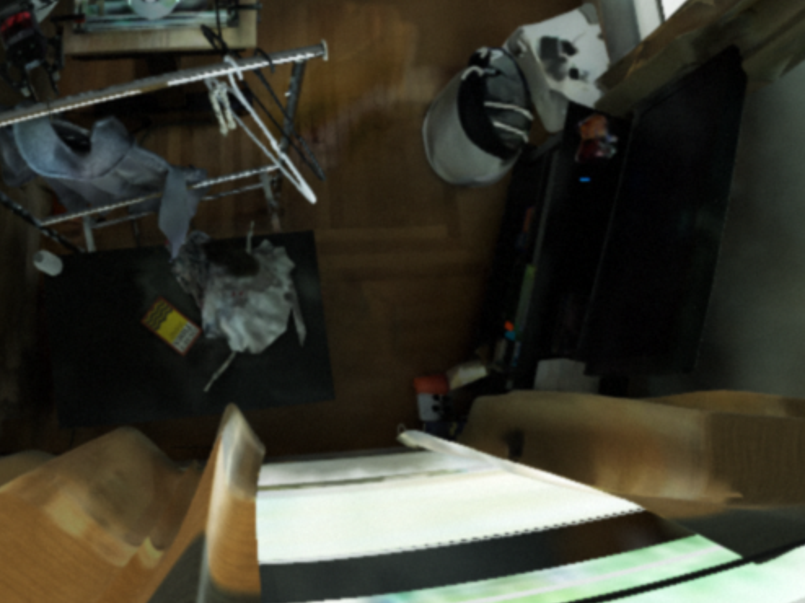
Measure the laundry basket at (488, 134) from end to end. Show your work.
Real size ≈ 53.3 cm
Edges: (438, 175), (522, 73)
Size in pixels = √((522 - 438)² + (175 - 73)²) = 132 px
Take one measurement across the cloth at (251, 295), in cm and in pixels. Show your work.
Real size ≈ 37.9 cm
Edges: (181, 285), (298, 302)
Size in pixels = √((298 - 181)² + (302 - 285)²) = 118 px
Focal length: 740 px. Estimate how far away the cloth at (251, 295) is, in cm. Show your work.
Distance from the camera = focal length × real size / size in pixels = 740 × 37.9 / 118 = 237.7 cm
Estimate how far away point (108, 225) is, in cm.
263.6
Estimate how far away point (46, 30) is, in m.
2.34
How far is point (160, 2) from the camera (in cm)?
200.1
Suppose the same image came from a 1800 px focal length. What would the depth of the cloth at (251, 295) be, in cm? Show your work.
Distance from the camera = focal length × real size / size in pixels = 1800 × 37.9 / 118 = 578.1 cm
